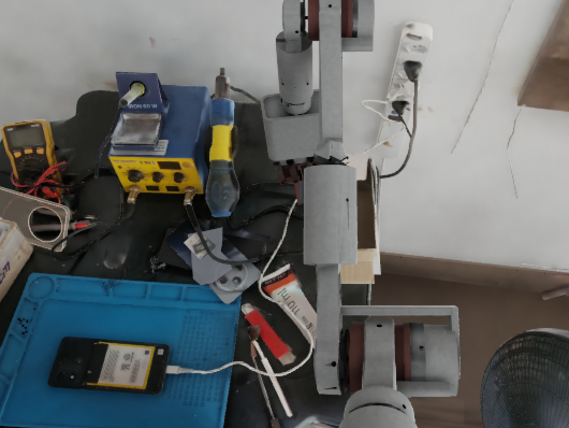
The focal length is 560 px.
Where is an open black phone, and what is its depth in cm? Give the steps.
Position in the image: (108, 365)
Edges: (53, 361), (193, 371)
Span in pixels = √((193 - 53)² + (371 - 361)²) = 140 px
Actual span ≈ 21.0 cm
Distance = focal length × actual span / span in pixels = 560 × 21.0 / 140 = 84.0 cm
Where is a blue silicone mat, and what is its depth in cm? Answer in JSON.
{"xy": [159, 307], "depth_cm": 90.2}
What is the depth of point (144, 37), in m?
1.070
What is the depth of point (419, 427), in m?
1.535
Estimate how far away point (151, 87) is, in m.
0.943
